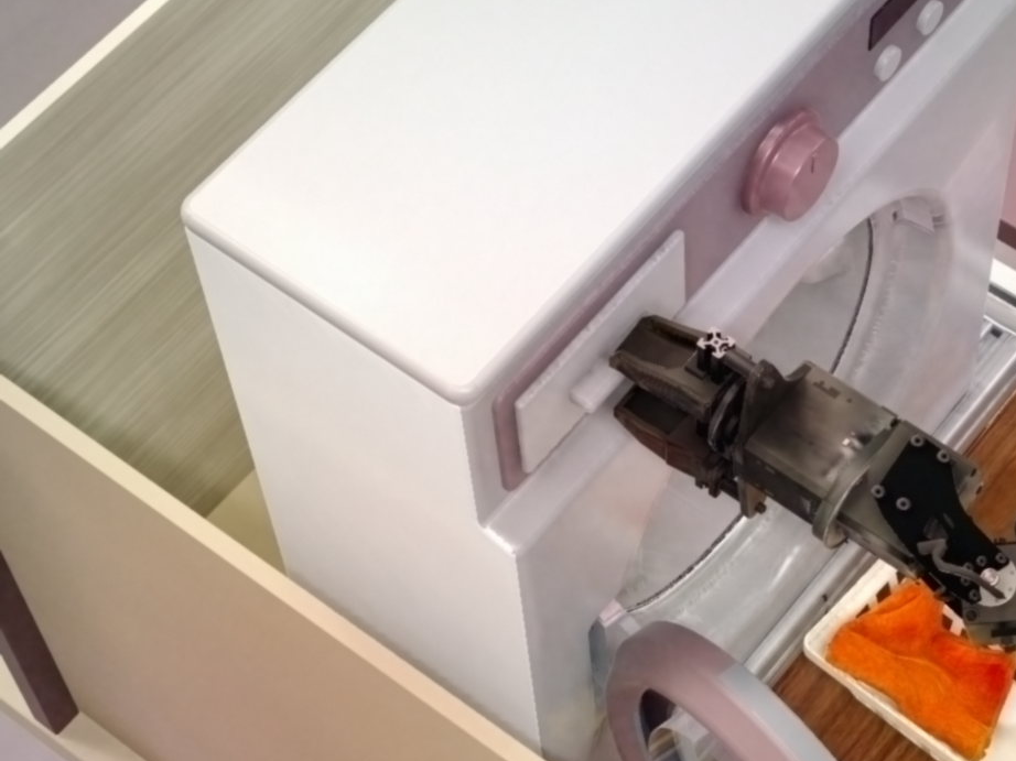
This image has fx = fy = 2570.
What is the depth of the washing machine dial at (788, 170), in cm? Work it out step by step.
Physical size ≈ 4.7 cm
Endpoints: (761, 217), (820, 119)
Size in the image = √((820 - 761)² + (217 - 119)²) = 114 px
Distance = focal length · physical size / size in the image = 2570 · 4.7 / 114 = 106.0 cm
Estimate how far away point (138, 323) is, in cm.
140.5
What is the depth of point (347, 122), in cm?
98.1
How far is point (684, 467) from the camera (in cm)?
99.0
